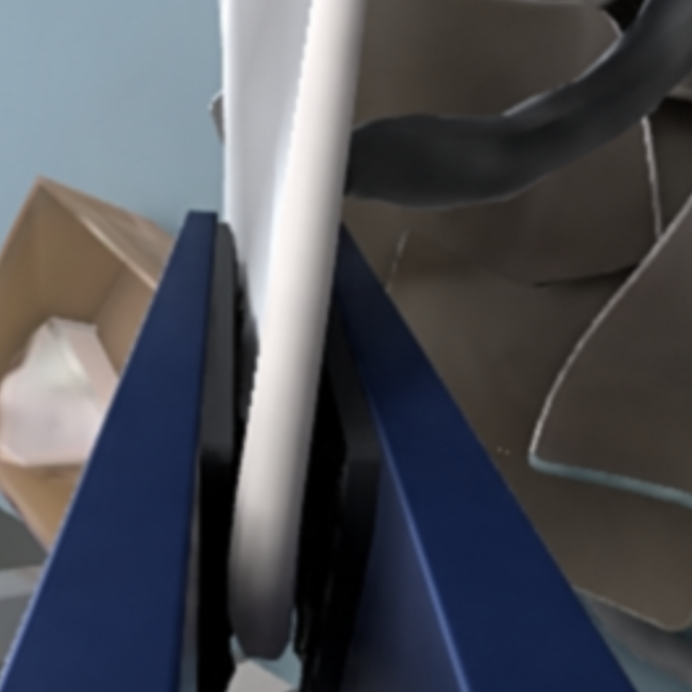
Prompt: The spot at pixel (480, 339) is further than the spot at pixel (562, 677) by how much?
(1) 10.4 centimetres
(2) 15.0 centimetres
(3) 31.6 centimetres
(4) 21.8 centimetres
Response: (3)

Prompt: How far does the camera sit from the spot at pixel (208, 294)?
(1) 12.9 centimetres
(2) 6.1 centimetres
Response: (2)

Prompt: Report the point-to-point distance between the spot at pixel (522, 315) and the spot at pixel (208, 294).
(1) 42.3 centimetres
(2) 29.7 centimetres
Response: (2)

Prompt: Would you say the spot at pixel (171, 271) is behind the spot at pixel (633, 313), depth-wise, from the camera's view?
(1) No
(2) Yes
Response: (1)

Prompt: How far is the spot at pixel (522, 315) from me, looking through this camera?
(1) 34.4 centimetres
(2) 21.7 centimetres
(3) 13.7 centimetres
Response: (1)

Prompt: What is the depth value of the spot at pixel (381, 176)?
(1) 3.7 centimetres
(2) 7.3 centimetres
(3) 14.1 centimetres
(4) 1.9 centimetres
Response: (3)

